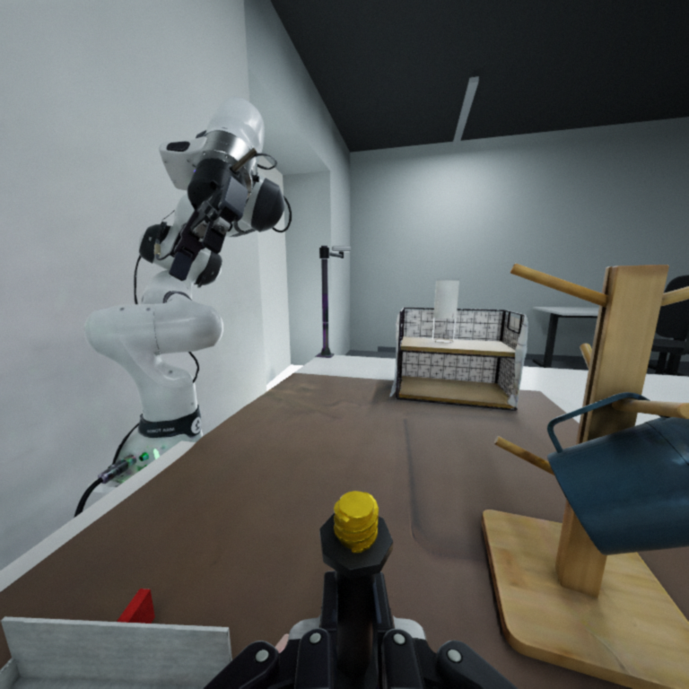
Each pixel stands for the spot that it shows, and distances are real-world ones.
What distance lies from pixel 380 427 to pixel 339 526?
0.55 metres

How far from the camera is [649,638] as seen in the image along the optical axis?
0.854 ft

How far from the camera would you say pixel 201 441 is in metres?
0.59

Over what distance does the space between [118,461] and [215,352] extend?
90.0 centimetres

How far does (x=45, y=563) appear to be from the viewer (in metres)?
0.34

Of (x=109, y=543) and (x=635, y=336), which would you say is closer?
(x=635, y=336)

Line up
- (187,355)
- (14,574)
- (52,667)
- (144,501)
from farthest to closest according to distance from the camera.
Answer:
(187,355), (144,501), (14,574), (52,667)

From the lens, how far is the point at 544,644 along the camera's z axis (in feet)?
0.84

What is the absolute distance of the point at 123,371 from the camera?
3.380ft

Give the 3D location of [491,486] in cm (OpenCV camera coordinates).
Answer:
(23.2, 22.5, 46.6)

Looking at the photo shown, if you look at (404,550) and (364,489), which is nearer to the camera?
(404,550)

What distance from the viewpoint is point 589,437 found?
268 millimetres

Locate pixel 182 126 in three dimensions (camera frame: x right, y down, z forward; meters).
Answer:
(-0.676, -0.912, 1.231)

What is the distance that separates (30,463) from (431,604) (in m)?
1.05

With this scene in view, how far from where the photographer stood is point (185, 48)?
1.23 metres

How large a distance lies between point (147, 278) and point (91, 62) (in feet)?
2.10

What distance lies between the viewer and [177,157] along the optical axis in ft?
1.41

